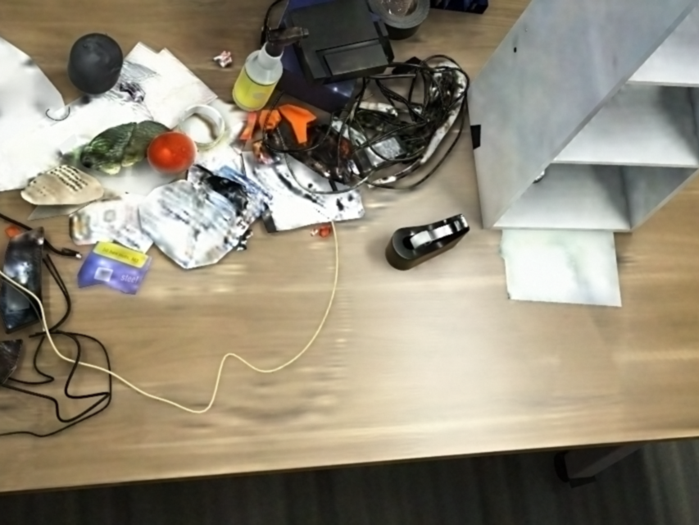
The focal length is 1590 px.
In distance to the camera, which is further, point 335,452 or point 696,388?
point 696,388

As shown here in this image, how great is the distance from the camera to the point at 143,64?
2.937m

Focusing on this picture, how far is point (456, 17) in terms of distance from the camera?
10.391 feet

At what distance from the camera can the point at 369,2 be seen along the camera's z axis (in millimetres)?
3064

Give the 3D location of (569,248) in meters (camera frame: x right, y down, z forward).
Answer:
(0.422, -0.026, 3.043)

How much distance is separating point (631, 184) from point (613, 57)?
0.630m

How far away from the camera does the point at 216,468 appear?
2.700 metres

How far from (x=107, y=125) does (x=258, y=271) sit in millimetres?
382

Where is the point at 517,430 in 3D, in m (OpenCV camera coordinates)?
(0.304, 0.304, 2.878)

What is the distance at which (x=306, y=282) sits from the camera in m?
2.870

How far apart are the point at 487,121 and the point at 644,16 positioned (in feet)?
2.112

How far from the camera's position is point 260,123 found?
115.22 inches

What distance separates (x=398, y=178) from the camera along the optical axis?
298.3 centimetres

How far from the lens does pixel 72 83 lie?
9.364ft

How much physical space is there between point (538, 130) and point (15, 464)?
1.054 m

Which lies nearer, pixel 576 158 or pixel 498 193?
pixel 576 158
